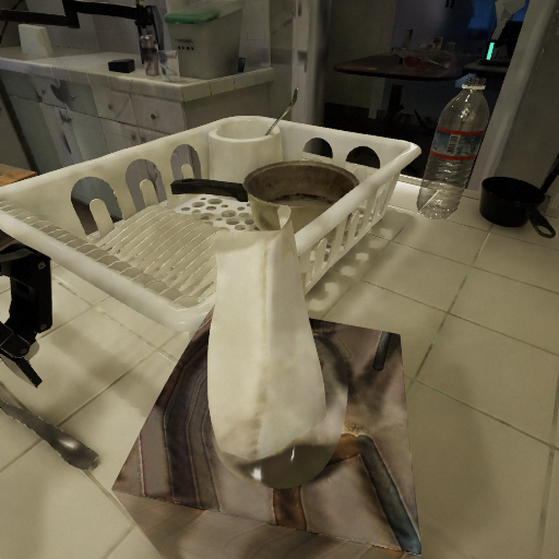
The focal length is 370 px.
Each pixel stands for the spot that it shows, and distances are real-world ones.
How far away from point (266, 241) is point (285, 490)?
0.09 m

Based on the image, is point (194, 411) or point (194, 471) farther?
point (194, 411)

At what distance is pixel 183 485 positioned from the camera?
0.461 feet

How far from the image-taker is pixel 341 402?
0.17 meters

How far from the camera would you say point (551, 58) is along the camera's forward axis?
48.43 inches

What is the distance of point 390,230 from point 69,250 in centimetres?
42.6

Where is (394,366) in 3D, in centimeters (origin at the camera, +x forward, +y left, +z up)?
(18.6, -5.8, -4.4)

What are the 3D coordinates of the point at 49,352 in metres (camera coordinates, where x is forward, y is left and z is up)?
(0.363, 0.228, -0.072)

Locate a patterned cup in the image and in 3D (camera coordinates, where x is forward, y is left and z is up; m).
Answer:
[165, 66], at (1.499, 0.468, 0.875)

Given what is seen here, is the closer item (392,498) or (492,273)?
(392,498)

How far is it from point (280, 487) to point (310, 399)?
35 mm

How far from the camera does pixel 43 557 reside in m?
0.23

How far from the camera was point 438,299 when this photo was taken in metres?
0.42

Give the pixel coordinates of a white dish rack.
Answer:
(31,211)

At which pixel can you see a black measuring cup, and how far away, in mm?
(510, 212), 537 mm

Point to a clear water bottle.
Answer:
[466, 108]

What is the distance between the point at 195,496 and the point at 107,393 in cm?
22.4

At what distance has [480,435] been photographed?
0.29 m

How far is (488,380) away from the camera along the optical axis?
13.16 inches

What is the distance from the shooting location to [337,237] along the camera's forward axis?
1.385ft

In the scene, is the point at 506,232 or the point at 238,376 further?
the point at 506,232
